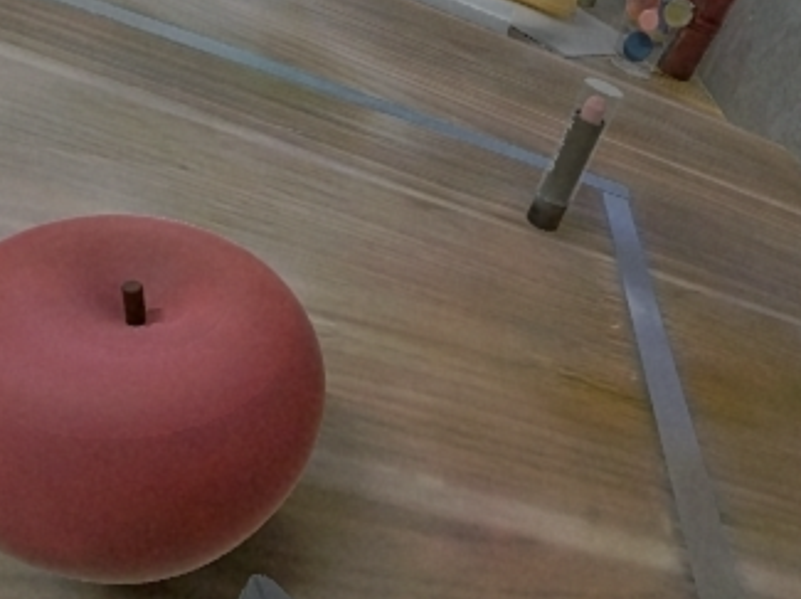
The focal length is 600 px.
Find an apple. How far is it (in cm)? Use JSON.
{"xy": [124, 417], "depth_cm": 9.7}
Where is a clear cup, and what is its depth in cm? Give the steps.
Position in the image: (654, 30)
Opposite edges: (621, 22), (675, 36)
Size in the image = sqrt((675 - 621)^2 + (36 - 22)^2) = 56 px
True size: about 7.0 cm
Depth = focal length * true size / size in the image = 600 * 7.0 / 56 = 75.0 cm
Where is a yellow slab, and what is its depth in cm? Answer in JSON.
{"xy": [565, 6], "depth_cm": 91.1}
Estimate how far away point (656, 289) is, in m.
0.318
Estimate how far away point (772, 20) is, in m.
0.780
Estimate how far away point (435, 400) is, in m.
0.210
